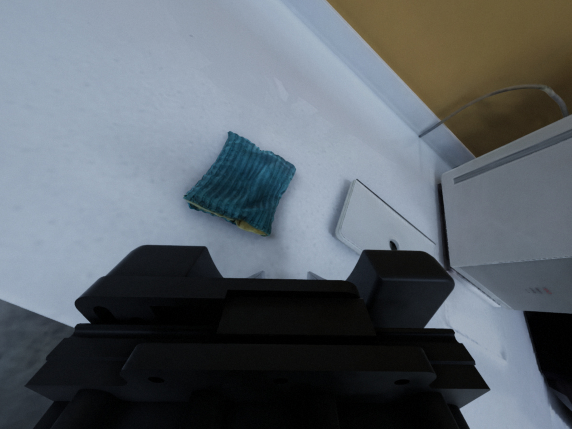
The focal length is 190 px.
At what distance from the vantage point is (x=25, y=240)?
0.13m

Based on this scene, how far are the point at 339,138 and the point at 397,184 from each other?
0.492 ft

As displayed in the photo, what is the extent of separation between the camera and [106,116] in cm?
17.3

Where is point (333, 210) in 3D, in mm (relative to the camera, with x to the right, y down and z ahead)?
(67, -7, 258)

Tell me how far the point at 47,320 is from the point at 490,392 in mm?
1198

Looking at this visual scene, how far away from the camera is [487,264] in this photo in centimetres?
27.2

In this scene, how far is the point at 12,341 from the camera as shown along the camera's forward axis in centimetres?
63.6

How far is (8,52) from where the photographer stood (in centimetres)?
15.8

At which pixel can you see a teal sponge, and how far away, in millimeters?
[228, 184], 180 millimeters

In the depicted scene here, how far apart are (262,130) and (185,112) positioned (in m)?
0.09

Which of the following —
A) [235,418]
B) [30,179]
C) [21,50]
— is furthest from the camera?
[21,50]

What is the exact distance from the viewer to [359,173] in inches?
12.38

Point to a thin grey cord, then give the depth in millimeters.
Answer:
[548,89], 314 millimeters

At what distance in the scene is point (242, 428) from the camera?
3.4cm

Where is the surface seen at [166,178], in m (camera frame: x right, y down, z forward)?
(-0.110, -0.034, 0.178)

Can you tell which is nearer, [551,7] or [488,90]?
[551,7]

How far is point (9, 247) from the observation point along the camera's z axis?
124 millimetres

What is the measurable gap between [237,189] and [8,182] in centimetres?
15.0

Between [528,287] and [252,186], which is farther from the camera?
[528,287]
